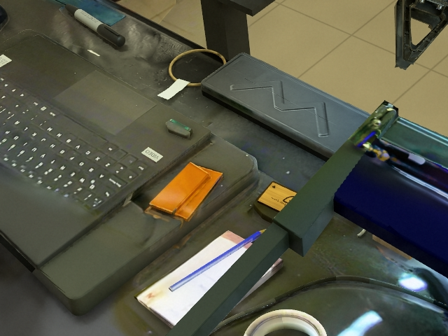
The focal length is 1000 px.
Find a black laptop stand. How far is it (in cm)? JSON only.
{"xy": [120, 255], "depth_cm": 113.4}
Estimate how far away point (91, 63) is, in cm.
141.4
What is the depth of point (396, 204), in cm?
93.0
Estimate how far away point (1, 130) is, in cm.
130.4
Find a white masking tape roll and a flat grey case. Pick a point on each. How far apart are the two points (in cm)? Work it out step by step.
White masking tape roll: pixel (269, 323), depth ≈ 105.9 cm
Flat grey case: pixel (231, 83), depth ≈ 134.8 cm
Difference across the image ≈ 28.2 cm
Depth difference = 134.8 - 105.9 = 28.9 cm
Total distance = sqrt(difference across the image^2 + depth difference^2) = sqrt(28.2^2 + 28.9^2) = 40.4 cm
